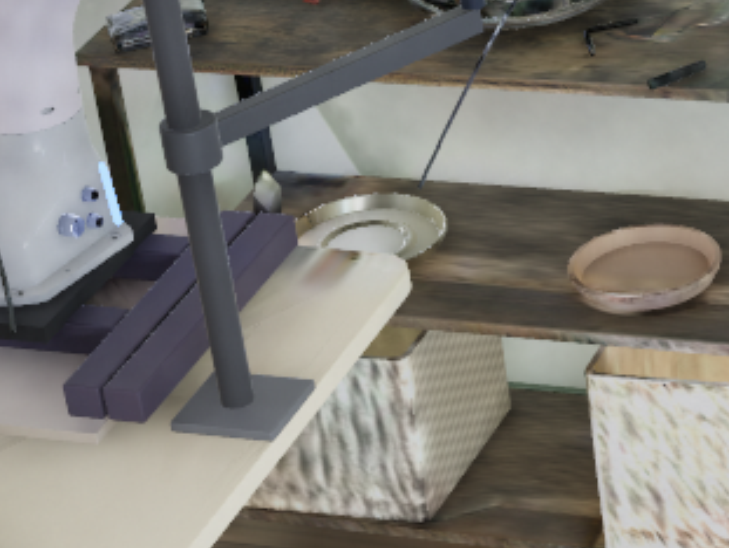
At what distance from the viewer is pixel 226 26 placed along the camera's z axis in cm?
395.3

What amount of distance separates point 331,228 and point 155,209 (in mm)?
389

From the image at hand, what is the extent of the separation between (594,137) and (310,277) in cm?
78.7

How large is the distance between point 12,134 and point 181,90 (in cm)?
36.7

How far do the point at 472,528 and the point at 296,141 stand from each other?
578 mm

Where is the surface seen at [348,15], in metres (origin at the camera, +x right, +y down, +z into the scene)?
(-0.019, -0.301, 3.931)

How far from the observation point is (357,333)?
3.352 meters

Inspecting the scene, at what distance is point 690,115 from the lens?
13.411 feet

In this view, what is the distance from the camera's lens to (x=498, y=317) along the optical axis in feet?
12.913

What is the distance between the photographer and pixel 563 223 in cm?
411.6

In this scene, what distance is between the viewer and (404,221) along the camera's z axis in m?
4.176

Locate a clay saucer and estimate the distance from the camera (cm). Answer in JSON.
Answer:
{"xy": [638, 268], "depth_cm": 397.3}

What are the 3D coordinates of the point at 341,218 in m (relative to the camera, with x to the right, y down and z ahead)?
(-0.029, -0.068, 4.206)

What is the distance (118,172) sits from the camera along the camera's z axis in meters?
4.022

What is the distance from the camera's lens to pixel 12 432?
128.85 inches
